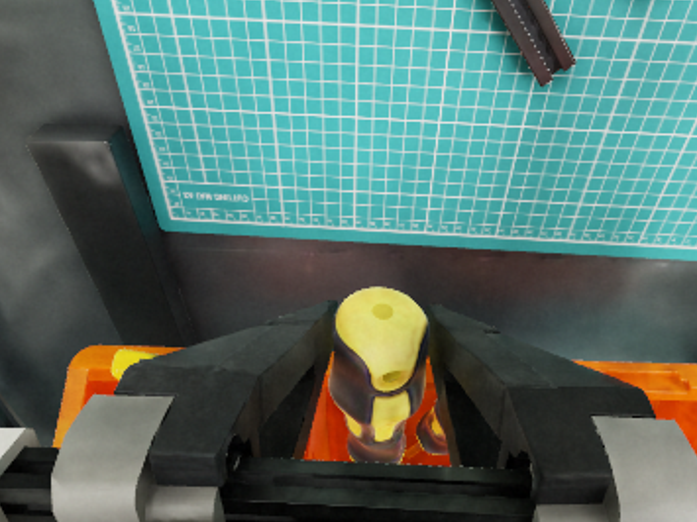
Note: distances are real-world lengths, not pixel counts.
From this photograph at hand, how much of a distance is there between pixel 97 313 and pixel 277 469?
423 millimetres

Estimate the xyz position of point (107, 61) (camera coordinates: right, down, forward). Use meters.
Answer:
(-0.139, -0.112, 0.333)

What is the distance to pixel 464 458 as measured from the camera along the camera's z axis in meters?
0.12

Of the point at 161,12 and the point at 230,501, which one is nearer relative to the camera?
the point at 230,501

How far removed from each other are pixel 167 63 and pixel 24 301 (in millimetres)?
261

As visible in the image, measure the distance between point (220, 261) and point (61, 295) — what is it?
0.15m

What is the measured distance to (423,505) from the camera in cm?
8.0

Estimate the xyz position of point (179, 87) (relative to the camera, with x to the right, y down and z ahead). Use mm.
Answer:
(-98, -99, 333)

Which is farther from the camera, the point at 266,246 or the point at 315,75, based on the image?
the point at 266,246

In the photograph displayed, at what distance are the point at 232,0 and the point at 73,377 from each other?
0.685 ft

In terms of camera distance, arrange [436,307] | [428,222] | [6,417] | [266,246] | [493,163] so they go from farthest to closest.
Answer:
[6,417] > [266,246] > [428,222] > [493,163] > [436,307]

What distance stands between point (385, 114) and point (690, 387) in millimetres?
220

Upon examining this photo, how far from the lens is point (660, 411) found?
0.939ft

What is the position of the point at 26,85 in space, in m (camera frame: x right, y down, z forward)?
(-0.192, -0.102, 0.345)

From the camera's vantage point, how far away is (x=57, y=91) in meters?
0.35

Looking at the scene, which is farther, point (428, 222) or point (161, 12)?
point (428, 222)

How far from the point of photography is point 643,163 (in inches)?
13.20

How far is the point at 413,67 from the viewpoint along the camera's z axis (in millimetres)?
314

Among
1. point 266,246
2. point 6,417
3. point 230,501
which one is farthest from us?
point 6,417

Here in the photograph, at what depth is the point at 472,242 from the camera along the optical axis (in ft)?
1.25

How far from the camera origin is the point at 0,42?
1.086ft

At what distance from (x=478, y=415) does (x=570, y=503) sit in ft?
0.18

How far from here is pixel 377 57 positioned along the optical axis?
313 millimetres
